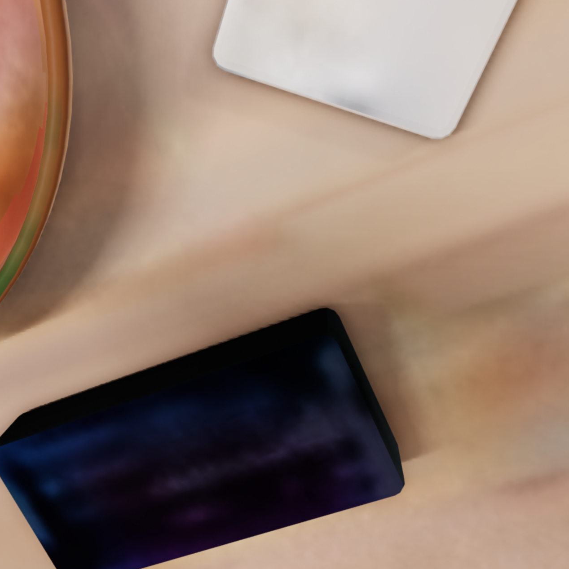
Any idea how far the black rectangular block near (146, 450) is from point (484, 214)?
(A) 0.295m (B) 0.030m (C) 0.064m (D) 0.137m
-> (D) 0.137m
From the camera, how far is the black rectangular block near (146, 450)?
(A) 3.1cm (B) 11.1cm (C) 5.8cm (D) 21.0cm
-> (D) 21.0cm
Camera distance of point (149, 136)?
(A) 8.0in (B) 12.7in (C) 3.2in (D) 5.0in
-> (A) 8.0in
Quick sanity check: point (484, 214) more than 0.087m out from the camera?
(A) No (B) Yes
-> (B) Yes
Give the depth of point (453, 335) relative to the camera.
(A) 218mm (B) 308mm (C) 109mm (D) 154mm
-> (A) 218mm
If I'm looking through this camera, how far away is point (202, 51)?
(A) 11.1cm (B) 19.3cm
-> (B) 19.3cm
